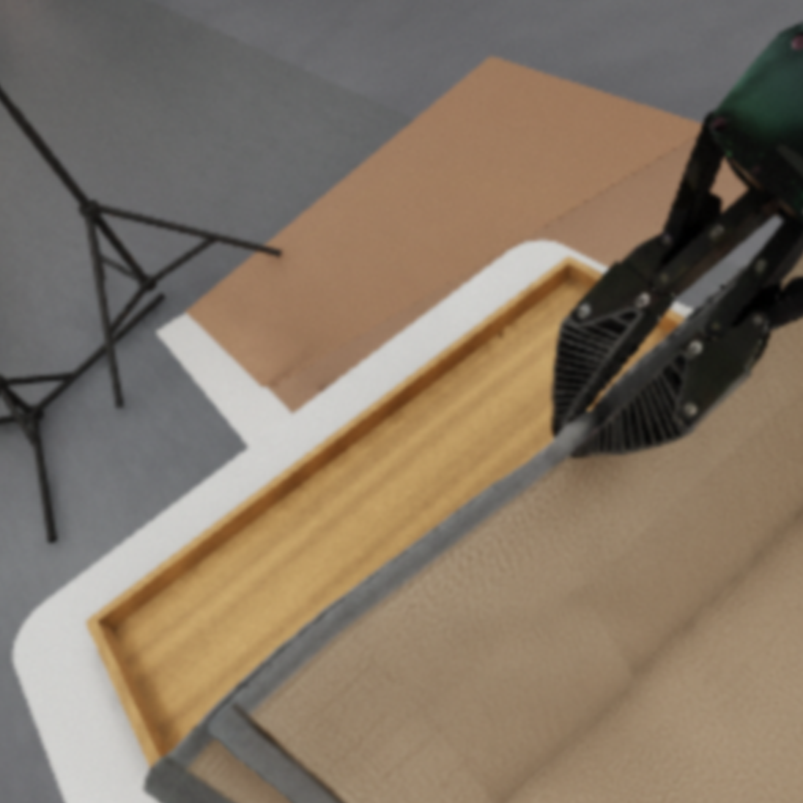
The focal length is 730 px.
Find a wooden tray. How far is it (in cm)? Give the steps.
Position in the image: (171, 568)
Opposite edges: (101, 623), (569, 268)
Span in pixels = √((569 - 101)² + (623 - 268)²) = 587 px
True span ≈ 48.2 cm
Distance = focal length × true span / span in pixels = 730 × 48.2 / 587 = 59.9 cm
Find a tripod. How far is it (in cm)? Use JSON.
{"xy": [91, 217], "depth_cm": 190.5}
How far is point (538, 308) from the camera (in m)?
0.654
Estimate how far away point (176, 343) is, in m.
2.090
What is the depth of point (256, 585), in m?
0.550
